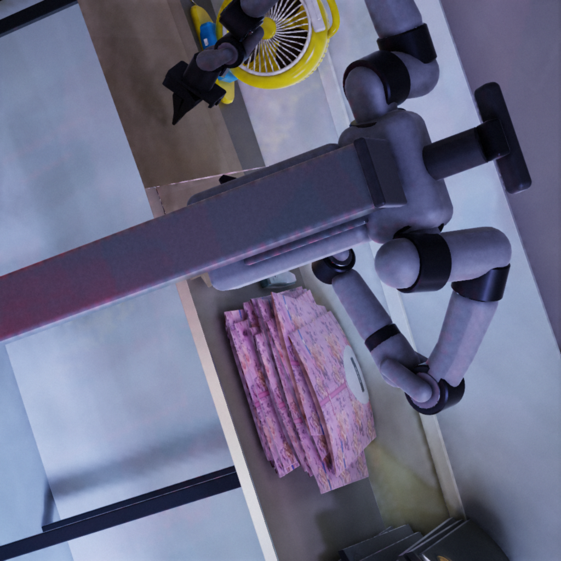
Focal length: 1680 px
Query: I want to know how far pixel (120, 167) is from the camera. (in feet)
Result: 12 feet
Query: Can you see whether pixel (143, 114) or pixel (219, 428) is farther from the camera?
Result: pixel (219, 428)
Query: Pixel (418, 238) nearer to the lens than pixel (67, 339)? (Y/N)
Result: Y
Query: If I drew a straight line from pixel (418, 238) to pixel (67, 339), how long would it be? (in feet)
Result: 4 feet
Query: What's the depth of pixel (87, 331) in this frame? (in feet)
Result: 12 feet
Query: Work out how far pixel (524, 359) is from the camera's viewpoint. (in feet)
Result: 11 feet
